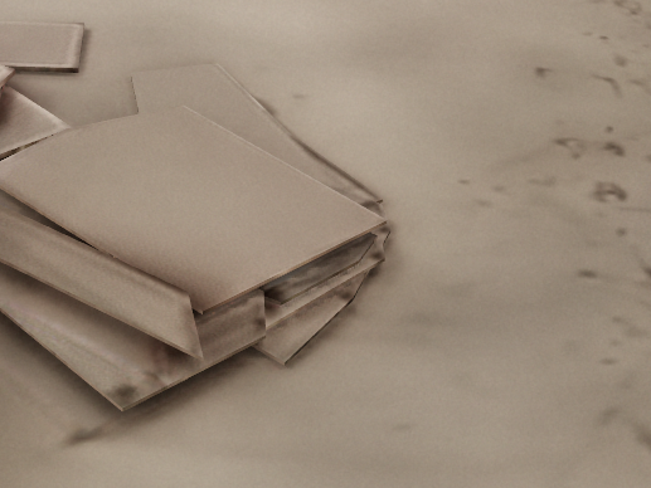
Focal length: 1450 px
Question: Find the distance between the point at <38, 175> and the camera.
a) 186 mm
b) 387 mm
c) 808 mm
d) 89 mm
Answer: c)

Question: Need depth of the beige panel @ <184, 196> from the camera.
a) 799 mm
b) 366 mm
Answer: a)

Question: camera to the point at <134, 121> distance pls
a) 2720 mm
b) 862 mm
c) 1531 mm
Answer: b)

Question: How far off is the point at <301, 198> from whoever took this picture?
a) 522 mm
b) 806 mm
c) 338 mm
Answer: b)

Question: Checking: how far is the beige panel @ <184, 196> from the point at <82, 215>?
a) 58 mm
b) 121 mm
Answer: a)

Question: What's the camera's distance to the point at <82, 215>?
a) 365 mm
b) 778 mm
Answer: b)

